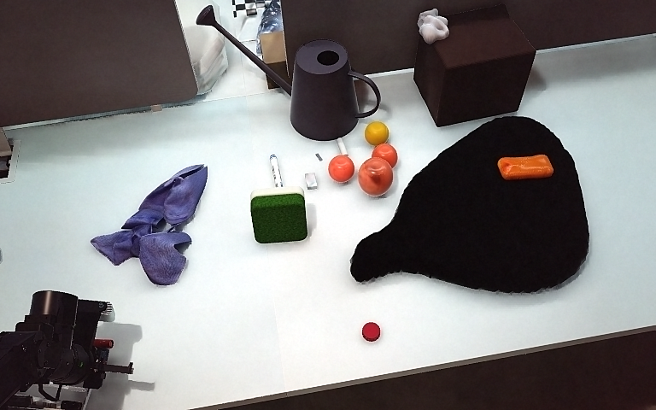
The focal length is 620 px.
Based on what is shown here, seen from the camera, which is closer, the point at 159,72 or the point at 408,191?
the point at 408,191

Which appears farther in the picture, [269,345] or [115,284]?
[115,284]

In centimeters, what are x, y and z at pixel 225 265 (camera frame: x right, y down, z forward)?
(-19.0, 11.2, 114.9)

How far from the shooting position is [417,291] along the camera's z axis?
110.3 cm

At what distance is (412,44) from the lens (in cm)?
136.5

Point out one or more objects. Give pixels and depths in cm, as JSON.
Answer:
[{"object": "green sponge", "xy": [288, 224], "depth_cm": 114.2}, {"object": "orange packet", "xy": [510, 172], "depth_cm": 114.5}, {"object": "dark brown box", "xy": [471, 67], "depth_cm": 121.2}, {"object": "purple cloth", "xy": [161, 255], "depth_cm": 110.4}, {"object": "dark watering can", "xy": [334, 91], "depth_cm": 123.4}, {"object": "toy tomato", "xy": [346, 170], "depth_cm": 121.9}]

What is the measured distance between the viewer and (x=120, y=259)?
45.48 inches

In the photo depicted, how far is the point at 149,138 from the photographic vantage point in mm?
1344

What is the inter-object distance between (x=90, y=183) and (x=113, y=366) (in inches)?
19.02

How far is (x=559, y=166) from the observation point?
1.18 meters

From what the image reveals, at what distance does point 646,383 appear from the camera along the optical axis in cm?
174.2

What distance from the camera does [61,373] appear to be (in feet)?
2.76

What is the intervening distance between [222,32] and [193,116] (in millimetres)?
211

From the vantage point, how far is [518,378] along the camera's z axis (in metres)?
1.76

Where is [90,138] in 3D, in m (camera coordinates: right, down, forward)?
(-0.522, -0.145, 1.350)

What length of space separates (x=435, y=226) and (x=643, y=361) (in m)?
1.06

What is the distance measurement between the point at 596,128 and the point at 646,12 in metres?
0.33

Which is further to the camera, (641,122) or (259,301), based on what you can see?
(641,122)
